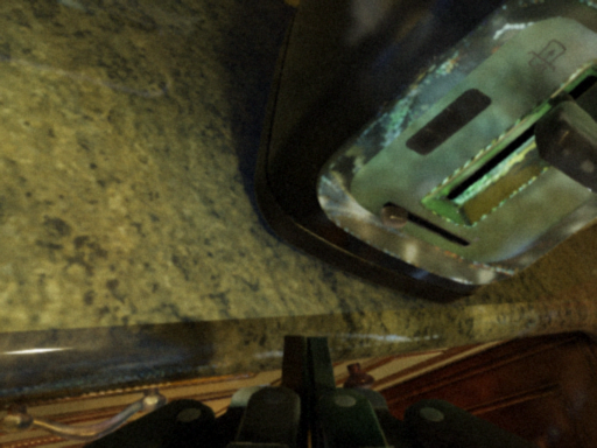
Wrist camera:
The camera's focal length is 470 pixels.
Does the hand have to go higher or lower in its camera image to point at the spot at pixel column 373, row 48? up
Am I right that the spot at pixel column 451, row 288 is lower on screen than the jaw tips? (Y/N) N
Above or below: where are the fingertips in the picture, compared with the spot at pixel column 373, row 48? below
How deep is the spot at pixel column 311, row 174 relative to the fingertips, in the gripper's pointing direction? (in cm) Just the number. 8.0
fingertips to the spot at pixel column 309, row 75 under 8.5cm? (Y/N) N
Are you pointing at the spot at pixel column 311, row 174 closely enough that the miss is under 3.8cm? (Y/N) N
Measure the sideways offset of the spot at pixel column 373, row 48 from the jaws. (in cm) 2.8 right
